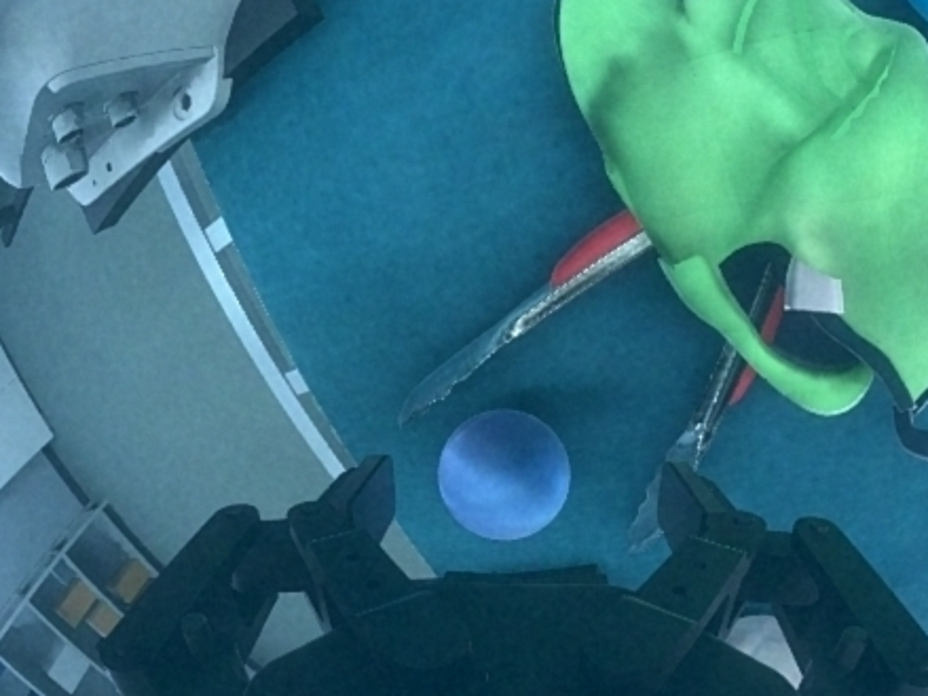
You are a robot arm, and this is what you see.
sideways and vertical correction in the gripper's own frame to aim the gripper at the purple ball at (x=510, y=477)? Left 0.7 centimeters, then down 1.5 centimeters
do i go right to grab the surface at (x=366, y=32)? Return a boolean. False
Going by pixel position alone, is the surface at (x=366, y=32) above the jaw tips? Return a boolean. True
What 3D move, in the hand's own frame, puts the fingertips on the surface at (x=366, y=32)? Left 6.5 centimeters, then up 16.9 centimeters, then forward 3.4 centimeters
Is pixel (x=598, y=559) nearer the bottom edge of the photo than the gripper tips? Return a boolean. True
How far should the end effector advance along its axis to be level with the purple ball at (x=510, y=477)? 3.5 centimeters
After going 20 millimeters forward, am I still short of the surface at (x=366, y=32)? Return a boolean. True
